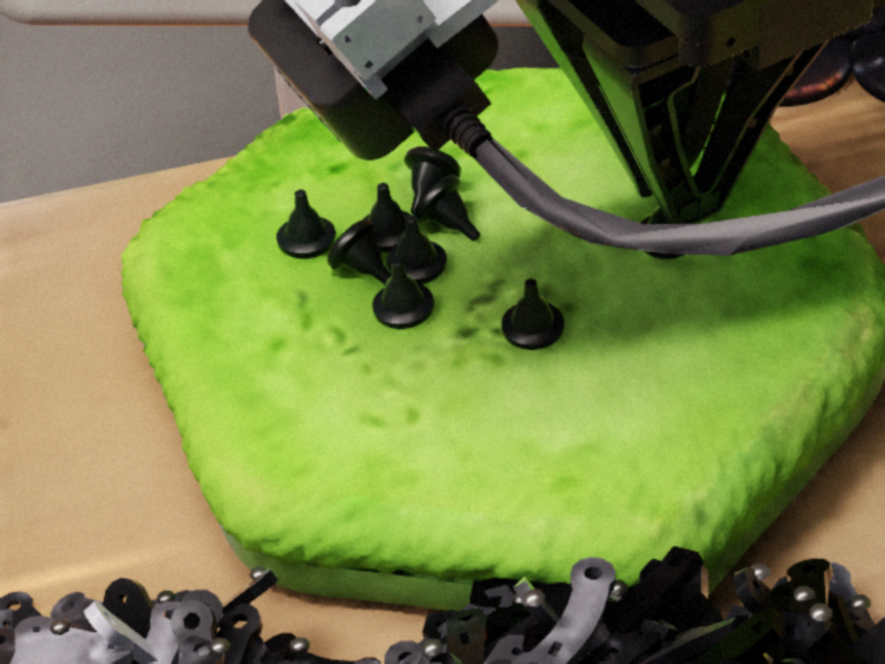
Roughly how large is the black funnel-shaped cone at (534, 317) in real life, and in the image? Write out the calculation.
Real span ≈ 1.4 cm
Endpoints: (509, 342), (549, 303)
Span in pixels = sqrt((549 - 509)^2 + (342 - 303)^2) = 56 px
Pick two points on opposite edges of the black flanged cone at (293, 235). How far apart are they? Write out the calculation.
Real span ≈ 1.4 cm
Endpoints: (279, 248), (319, 215)
Span in pixels = sqrt((319 - 279)^2 + (248 - 215)^2) = 52 px
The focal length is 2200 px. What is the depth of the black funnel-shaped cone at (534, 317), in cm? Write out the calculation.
Distance = focal length * real span / span in pixels = 2200 * 1.4 / 56 = 55.0 cm
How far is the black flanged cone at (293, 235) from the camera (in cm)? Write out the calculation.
Distance = focal length * real span / span in pixels = 2200 * 1.4 / 52 = 59.2 cm
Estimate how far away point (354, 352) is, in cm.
55.0
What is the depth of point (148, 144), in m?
1.771
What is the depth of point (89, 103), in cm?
181.6
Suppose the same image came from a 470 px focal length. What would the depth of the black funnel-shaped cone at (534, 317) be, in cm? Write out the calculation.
Distance = focal length * real span / span in pixels = 470 * 1.4 / 56 = 11.8 cm
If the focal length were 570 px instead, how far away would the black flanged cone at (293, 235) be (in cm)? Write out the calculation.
Distance = focal length * real span / span in pixels = 570 * 1.4 / 52 = 15.3 cm
